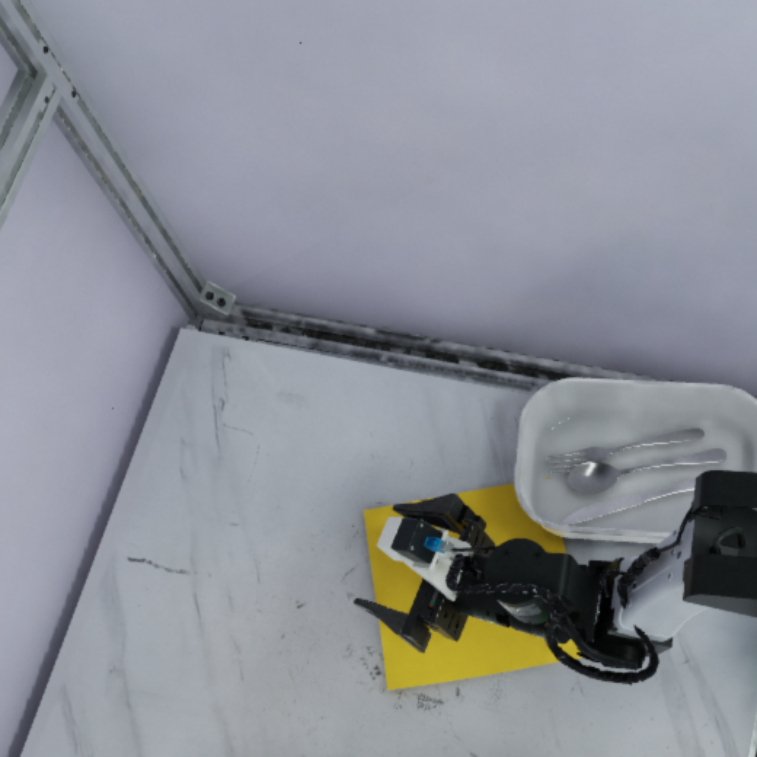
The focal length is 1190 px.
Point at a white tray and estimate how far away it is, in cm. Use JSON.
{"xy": [564, 414], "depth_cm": 128.0}
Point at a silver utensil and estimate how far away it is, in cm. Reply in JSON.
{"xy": [617, 502], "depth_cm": 124.1}
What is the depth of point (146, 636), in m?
1.247
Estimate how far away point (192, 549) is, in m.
1.278
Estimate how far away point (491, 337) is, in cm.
136.3
